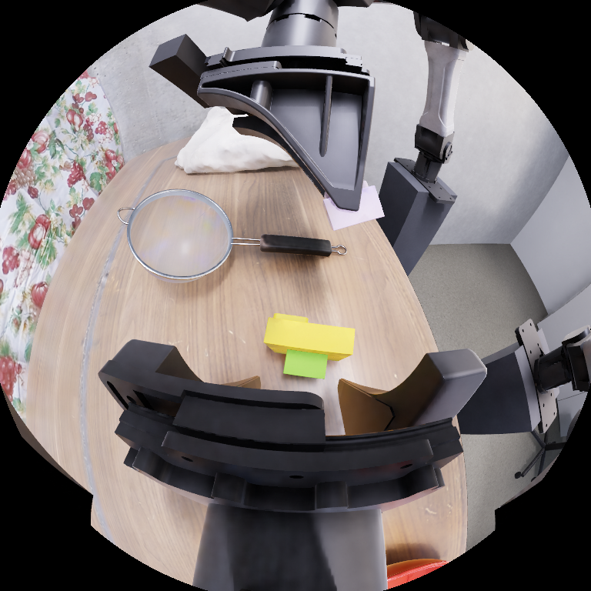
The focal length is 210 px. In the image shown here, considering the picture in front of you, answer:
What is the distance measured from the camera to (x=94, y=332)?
0.211 meters

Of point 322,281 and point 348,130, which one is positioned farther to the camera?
point 322,281

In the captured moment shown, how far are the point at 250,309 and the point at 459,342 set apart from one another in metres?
1.411

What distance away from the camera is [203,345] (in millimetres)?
209

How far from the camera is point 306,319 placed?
155mm

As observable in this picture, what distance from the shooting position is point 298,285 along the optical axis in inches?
9.64

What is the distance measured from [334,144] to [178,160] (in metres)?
0.508

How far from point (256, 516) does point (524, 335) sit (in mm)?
418

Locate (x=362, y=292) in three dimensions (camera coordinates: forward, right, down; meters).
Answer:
(0.240, 0.078, -0.004)

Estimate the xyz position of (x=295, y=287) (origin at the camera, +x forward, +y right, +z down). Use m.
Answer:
(0.244, 0.000, -0.009)

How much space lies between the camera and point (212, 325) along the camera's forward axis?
22.1 centimetres

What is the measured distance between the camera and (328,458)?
2.7 centimetres

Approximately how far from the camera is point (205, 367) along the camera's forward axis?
19.7cm

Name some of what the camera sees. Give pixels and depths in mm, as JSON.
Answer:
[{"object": "strainer", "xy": [171, 228], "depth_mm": 250}, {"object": "yellow block", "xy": [325, 344], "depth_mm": 145}, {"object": "pale lavender block", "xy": [342, 219], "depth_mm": 113}]

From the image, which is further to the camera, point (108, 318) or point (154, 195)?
point (108, 318)

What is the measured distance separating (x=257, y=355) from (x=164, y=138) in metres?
0.924

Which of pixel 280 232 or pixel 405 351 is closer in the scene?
pixel 405 351

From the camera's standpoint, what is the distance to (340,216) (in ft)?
0.371
